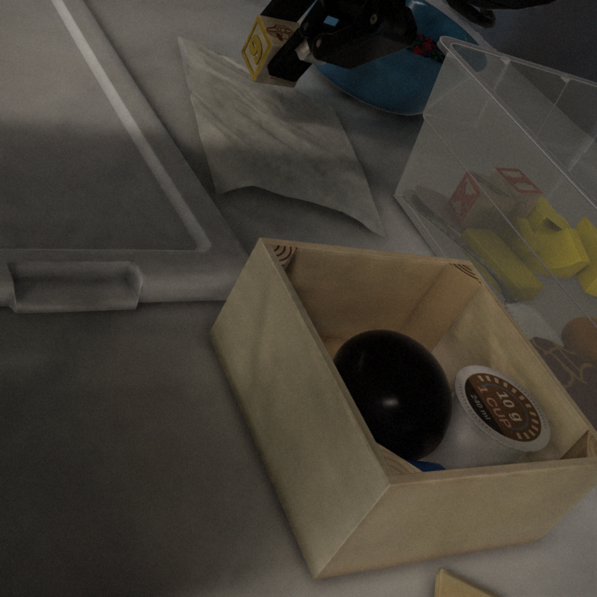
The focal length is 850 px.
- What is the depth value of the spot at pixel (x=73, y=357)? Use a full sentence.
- Seen from the camera, the spot at pixel (x=73, y=357) lies at a depth of 0.362 m.
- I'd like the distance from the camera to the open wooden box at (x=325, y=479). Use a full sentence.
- The distance between the lens and the open wooden box at (x=325, y=479) is 0.327 m.
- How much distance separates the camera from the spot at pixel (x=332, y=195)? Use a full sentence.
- Relative to the camera, the spot at pixel (x=332, y=195) sits at a depth of 0.556 m.
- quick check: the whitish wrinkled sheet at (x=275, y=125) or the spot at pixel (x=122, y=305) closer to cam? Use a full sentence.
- Looking at the whitish wrinkled sheet at (x=275, y=125) and the spot at pixel (x=122, y=305), the camera sits closer to the spot at pixel (x=122, y=305).
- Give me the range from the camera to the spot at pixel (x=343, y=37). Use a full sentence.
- In camera coordinates, the spot at pixel (x=343, y=37) has a depth of 0.470 m.
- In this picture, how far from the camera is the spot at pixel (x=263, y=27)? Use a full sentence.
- The spot at pixel (x=263, y=27) appears at a camera distance of 0.530 m.
